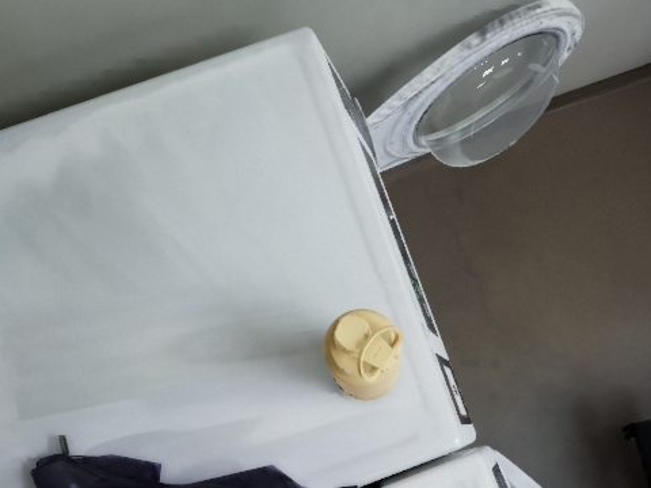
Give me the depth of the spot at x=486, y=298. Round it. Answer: ~2.2m.
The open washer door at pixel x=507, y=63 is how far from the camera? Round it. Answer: ~1.6m.
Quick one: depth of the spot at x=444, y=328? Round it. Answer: ~2.2m.
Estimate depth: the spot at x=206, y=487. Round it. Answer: ~1.0m.
